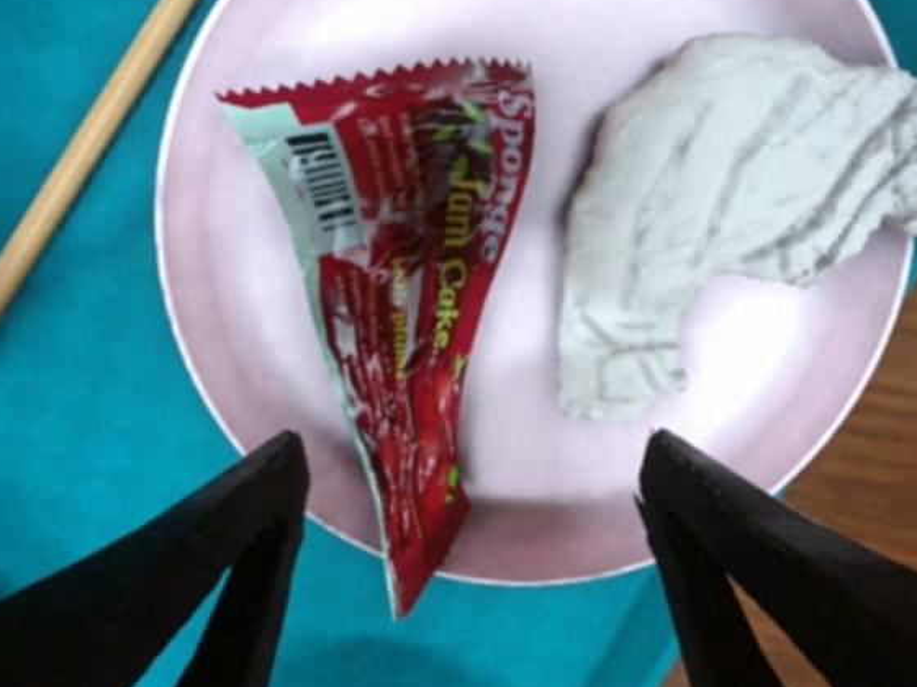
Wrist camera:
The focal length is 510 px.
The lateral and vertical move bringing the gripper in line with the red snack wrapper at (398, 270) is 18 millimeters to the left and 23 millimeters up.
The lateral and vertical move bringing the gripper in line with the wooden chopstick is 112 millimeters to the left and 36 millimeters up.
The lateral and vertical move bringing the gripper in line with the white crumpled tissue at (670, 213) is 45 millimeters to the right and 37 millimeters up.
The lateral and vertical move bringing the gripper in line with the point at (718, 213) is 57 millimeters to the right and 37 millimeters up.
